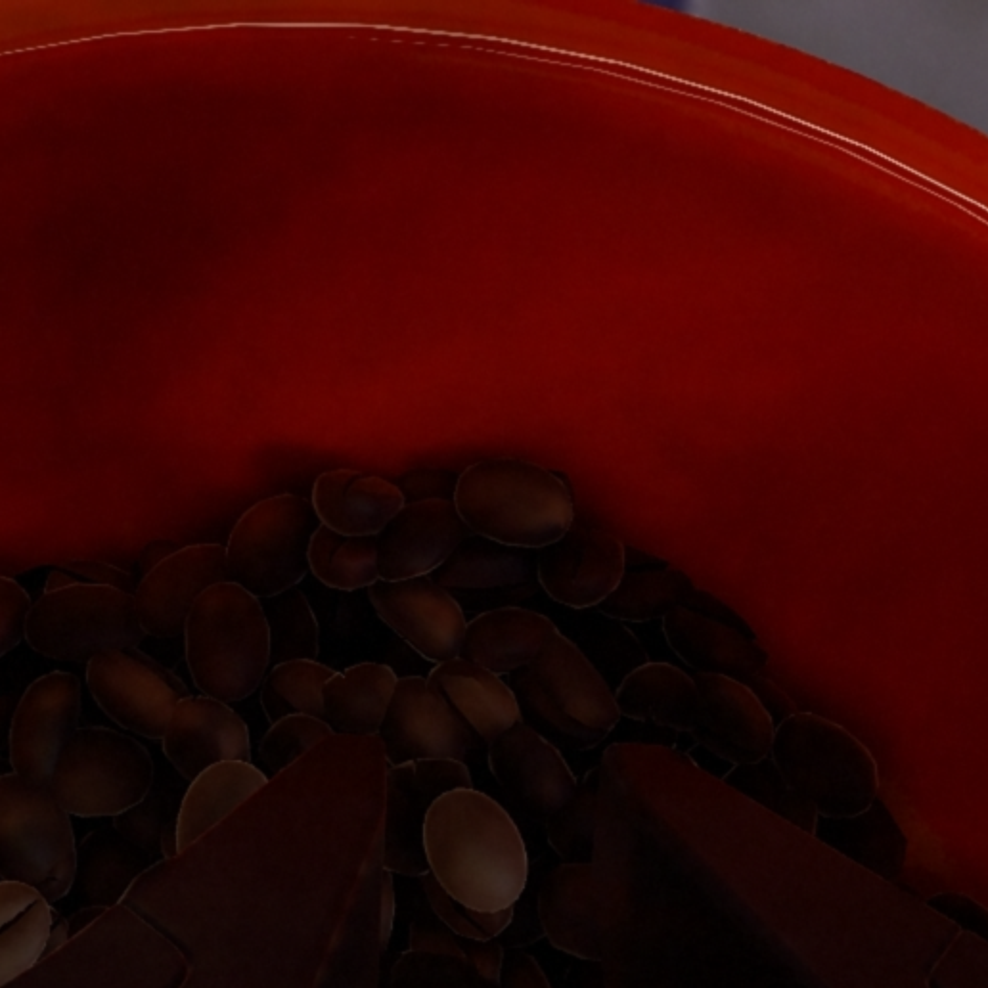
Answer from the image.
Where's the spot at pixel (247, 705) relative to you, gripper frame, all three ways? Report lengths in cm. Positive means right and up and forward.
-1.8, +0.0, +1.8
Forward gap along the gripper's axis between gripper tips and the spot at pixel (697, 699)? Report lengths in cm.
1.7
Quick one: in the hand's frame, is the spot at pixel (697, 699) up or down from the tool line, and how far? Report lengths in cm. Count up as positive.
+0.1
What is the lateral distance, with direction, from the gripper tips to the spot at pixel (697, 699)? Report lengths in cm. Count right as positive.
+1.8
